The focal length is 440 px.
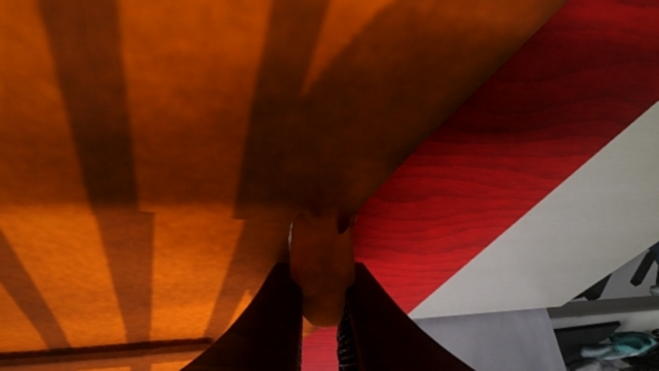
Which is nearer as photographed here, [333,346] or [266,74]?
[266,74]

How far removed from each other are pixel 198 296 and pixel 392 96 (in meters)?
0.092

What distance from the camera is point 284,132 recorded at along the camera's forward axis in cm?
7.8

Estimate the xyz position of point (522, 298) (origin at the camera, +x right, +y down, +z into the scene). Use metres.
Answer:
(0.226, 0.132, 0.514)

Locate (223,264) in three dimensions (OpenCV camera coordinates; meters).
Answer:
(-0.028, 0.021, 0.118)

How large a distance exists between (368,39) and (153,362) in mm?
158

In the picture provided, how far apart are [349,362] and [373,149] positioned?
4.7cm

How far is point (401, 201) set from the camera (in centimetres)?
11.1

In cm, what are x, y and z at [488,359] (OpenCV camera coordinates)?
(18.8, 20.5, 51.8)

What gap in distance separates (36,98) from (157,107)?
0.017m

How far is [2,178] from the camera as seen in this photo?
7.9 cm

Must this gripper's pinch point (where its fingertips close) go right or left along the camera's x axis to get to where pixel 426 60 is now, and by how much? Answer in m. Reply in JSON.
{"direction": "right", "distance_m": 0.018}

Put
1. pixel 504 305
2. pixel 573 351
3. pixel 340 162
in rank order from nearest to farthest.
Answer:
1. pixel 340 162
2. pixel 504 305
3. pixel 573 351

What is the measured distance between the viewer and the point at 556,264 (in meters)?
0.436

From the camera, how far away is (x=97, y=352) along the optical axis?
0.520ft

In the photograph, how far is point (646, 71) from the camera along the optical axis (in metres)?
0.082

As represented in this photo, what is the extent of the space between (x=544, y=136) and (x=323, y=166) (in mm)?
49

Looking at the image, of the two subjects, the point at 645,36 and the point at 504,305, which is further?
the point at 504,305

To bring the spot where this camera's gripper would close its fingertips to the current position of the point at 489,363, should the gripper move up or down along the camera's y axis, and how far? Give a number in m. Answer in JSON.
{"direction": "down", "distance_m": 0.180}

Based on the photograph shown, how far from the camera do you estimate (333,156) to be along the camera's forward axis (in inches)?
3.34

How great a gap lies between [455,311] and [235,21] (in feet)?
1.724

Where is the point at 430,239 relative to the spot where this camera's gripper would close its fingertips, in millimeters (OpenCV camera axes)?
(33, -13, 9)

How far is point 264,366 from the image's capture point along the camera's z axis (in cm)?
7.0

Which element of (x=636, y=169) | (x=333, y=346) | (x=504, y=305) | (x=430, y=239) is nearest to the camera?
(x=430, y=239)

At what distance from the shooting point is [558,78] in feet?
0.266

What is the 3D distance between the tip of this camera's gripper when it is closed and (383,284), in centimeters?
4.1

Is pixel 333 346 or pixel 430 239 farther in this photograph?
pixel 333 346
